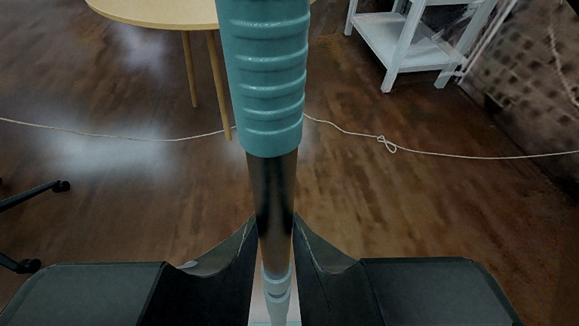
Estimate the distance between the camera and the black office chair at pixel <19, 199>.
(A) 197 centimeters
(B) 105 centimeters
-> (B) 105 centimeters
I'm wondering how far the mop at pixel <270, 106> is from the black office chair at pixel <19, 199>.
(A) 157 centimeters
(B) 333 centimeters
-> (A) 157 centimeters
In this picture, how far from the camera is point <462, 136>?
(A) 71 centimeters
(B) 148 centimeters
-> (B) 148 centimeters
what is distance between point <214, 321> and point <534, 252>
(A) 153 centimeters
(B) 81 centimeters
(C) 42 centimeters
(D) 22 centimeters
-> (A) 153 centimeters
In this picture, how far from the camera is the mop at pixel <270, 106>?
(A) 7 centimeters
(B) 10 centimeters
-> (A) 7 centimeters
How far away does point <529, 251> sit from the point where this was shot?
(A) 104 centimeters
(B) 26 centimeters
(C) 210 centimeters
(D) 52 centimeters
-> (A) 104 centimeters
